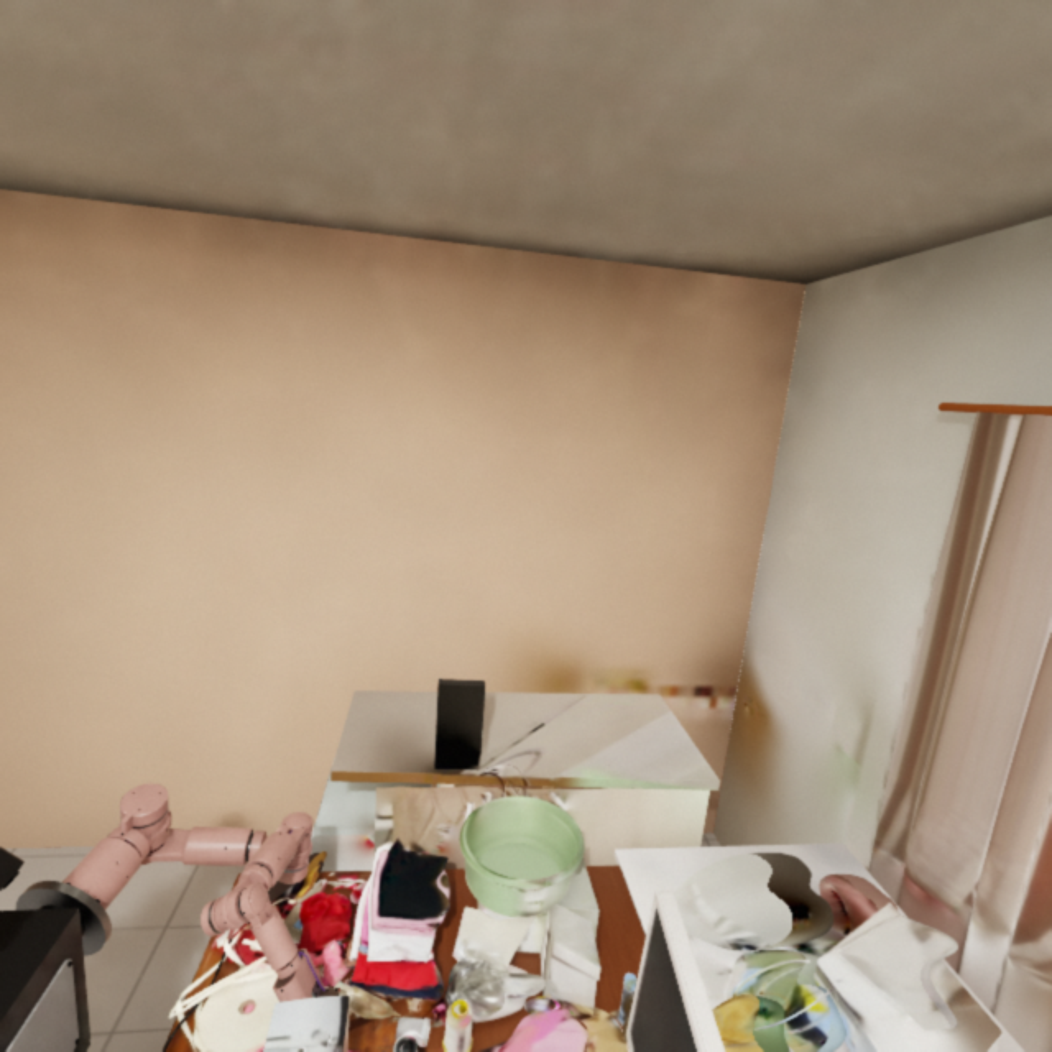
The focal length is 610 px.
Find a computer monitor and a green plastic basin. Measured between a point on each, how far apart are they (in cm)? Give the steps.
Computer monitor: pixel (671, 975), depth ≈ 96.9 cm
Green plastic basin: pixel (541, 847), depth ≈ 155.6 cm
Gap across the image ≈ 21.8 cm
Depth gap = 155.6 − 96.9 = 58.7 cm
Distance = √(gap across the image² + depth gap²) = √(21.8² + 58.7²) = 62.6 cm
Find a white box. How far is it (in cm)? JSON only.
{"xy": [890, 988], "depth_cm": 129.1}
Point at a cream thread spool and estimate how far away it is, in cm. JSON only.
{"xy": [456, 1038], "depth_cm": 116.3}
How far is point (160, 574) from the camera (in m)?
2.517
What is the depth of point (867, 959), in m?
1.355
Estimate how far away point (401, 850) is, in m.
1.451
